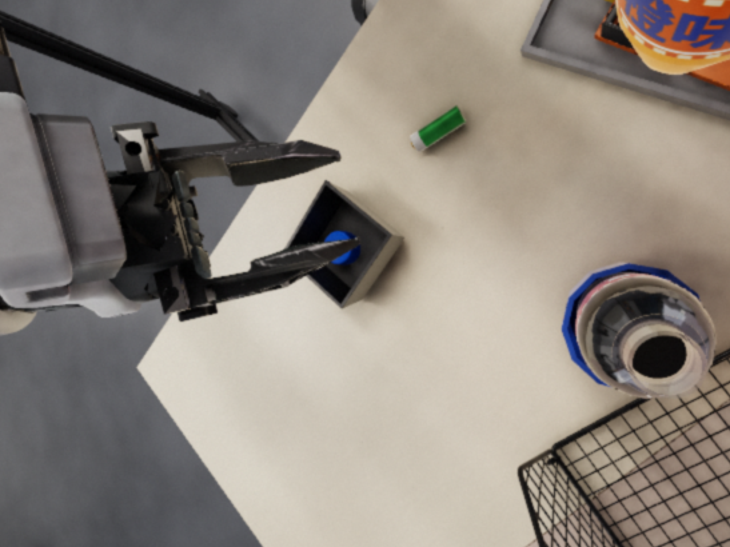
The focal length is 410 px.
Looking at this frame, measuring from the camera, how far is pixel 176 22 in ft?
5.234

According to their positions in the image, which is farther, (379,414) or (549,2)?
(379,414)

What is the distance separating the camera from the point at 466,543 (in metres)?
0.332

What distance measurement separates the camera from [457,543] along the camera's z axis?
0.336 m

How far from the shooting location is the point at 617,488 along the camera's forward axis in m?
0.275

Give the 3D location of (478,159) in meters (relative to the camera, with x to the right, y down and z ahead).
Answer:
(0.091, -0.090, 0.317)

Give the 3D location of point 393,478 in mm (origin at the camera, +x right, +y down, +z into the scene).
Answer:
(27, 186, 363)

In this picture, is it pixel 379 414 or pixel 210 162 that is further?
pixel 379 414

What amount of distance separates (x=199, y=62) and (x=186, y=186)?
5.358 ft

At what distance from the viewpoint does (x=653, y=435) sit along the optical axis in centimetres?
26.3

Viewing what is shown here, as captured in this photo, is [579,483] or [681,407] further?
[579,483]

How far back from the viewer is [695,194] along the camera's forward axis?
24.8cm

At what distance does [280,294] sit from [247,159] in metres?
0.239

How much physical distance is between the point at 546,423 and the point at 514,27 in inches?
11.93

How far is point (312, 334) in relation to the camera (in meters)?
0.398

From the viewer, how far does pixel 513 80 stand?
302 mm

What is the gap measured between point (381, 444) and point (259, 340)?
6.38 inches
